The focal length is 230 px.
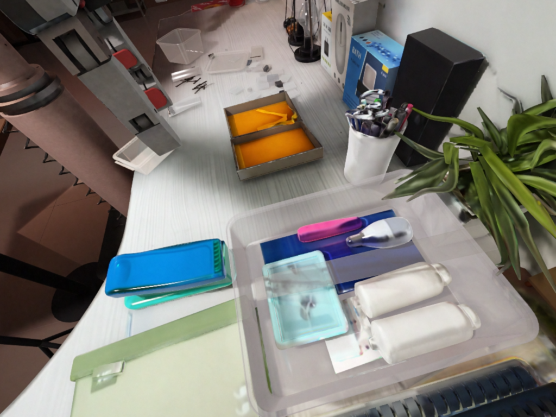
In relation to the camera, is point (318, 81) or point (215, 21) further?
point (215, 21)

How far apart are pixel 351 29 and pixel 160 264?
1.925 feet

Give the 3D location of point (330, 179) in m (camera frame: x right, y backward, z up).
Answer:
(0.106, -0.472, 0.059)

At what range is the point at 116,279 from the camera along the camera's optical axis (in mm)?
323

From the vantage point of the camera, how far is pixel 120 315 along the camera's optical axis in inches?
14.50

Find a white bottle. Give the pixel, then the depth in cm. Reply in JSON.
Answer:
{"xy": [385, 292], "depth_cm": 29.6}

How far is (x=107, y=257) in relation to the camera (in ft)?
3.30

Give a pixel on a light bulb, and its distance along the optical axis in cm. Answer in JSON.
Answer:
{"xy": [387, 232], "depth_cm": 34.0}

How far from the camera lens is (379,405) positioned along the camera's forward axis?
25.5 centimetres

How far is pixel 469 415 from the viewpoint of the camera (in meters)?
0.23

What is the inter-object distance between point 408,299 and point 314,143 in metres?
0.34

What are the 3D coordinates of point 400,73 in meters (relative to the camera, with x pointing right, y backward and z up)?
(0.213, -0.407, 0.236)

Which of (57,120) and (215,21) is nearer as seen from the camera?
(57,120)

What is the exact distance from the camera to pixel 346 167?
0.45 meters

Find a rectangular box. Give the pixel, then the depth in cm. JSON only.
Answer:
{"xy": [280, 130], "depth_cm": 55.1}

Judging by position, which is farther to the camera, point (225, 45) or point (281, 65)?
point (225, 45)

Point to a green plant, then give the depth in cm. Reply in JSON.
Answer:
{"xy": [499, 207], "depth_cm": 24.9}

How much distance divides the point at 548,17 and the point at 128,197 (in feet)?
3.42

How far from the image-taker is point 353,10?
0.47 meters

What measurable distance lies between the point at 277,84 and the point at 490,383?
28.86 inches

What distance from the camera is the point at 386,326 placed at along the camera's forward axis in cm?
27.7
